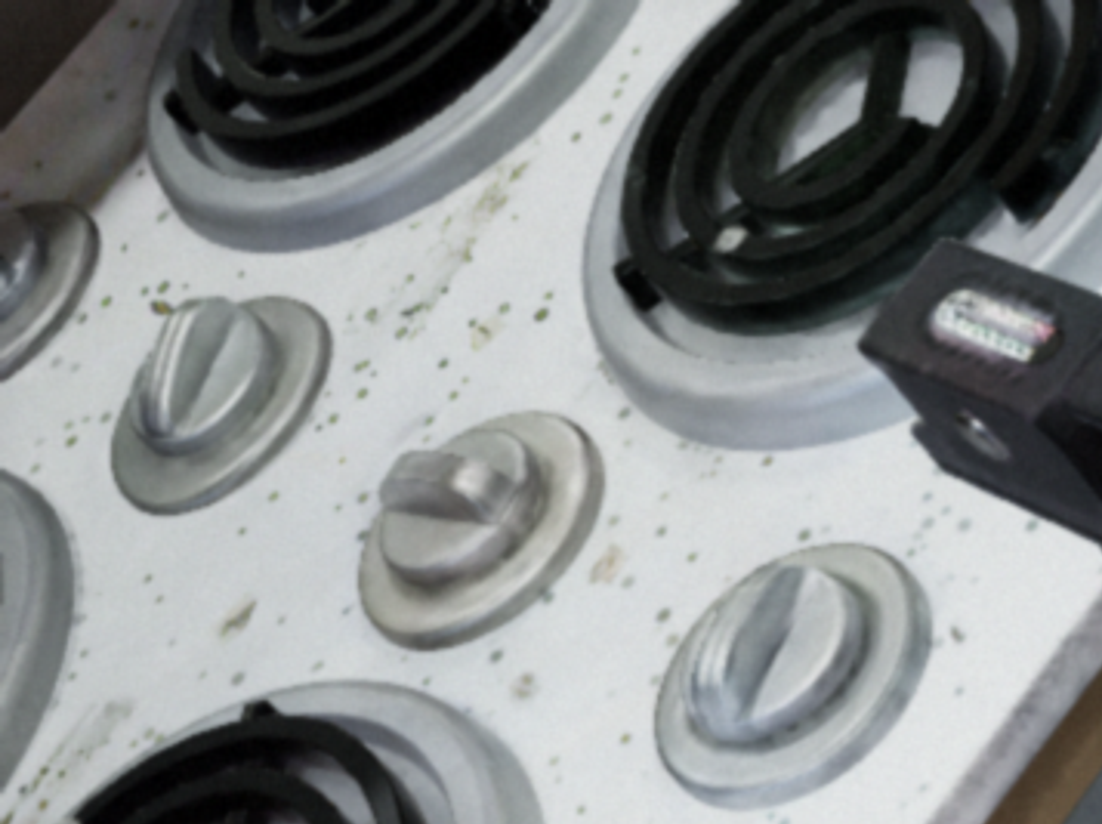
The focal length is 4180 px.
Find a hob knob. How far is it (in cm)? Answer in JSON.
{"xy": [730, 680], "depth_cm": 70.4}
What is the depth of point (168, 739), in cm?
78.3
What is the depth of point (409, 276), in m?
0.855
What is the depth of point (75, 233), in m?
0.923
